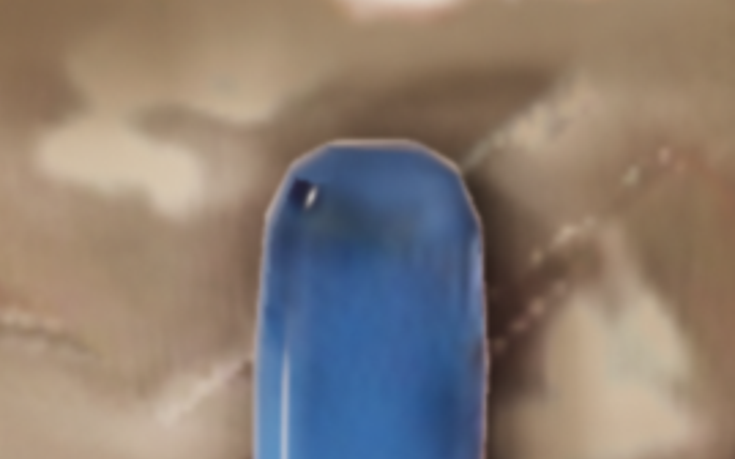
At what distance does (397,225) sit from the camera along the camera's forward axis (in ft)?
0.425

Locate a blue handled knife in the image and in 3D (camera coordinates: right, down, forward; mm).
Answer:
(397,452), at (2, 15, 134)

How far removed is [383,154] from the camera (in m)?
0.130

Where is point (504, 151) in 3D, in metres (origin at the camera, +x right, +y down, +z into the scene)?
(0.009, -0.005, 0.138)

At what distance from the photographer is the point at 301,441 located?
0.133m

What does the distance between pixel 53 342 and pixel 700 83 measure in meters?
0.048

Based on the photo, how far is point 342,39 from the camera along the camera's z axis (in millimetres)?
134

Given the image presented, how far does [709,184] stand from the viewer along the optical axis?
0.458ft

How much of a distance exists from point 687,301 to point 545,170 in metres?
0.014

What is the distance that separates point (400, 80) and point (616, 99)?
0.59 inches

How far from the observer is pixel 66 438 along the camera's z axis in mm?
143

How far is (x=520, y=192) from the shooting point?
5.46 inches

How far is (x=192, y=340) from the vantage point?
141 millimetres

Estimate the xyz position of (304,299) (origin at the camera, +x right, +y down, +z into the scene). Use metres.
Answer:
(-0.004, 0.005, 0.130)
